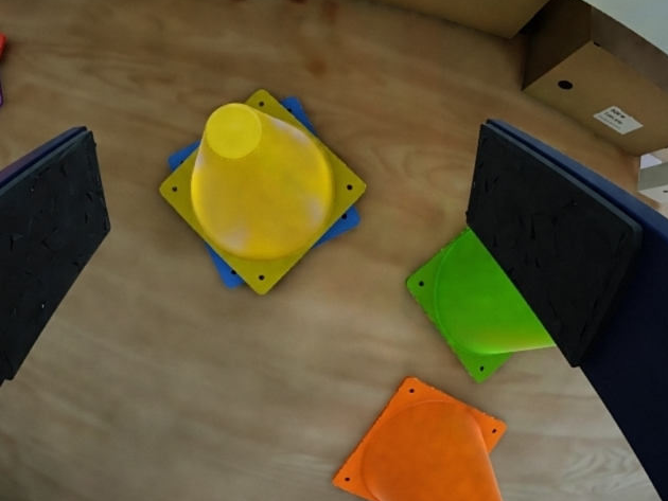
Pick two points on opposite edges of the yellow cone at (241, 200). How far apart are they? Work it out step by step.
Real size: about 12.7 cm
Opposite edges: (204, 239), (309, 131)
Size in pixels = sqrt((309 - 204)^2 + (239 - 131)^2) = 151 px
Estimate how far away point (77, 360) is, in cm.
33.0
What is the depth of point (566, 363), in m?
0.335
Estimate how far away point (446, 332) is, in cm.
33.3
